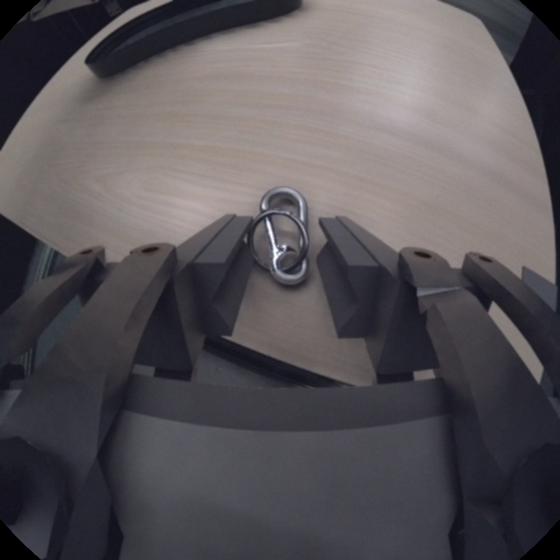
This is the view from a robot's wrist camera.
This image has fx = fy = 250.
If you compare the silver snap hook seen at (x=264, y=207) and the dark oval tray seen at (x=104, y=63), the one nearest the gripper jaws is the silver snap hook.
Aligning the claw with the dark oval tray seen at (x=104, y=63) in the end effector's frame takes 8.2 in left and 7.3 in up.
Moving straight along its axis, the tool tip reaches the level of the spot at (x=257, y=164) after 1.6 in.
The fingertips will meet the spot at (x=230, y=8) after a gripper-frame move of 2.2 in left, 8.6 in up and 5.7 in forward.
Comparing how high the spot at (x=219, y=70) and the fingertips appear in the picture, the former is higher.
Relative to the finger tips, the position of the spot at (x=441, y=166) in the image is higher.
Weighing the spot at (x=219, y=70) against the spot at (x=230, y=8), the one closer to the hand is the spot at (x=219, y=70).
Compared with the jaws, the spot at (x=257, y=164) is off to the left.
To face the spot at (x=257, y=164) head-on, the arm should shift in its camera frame up.
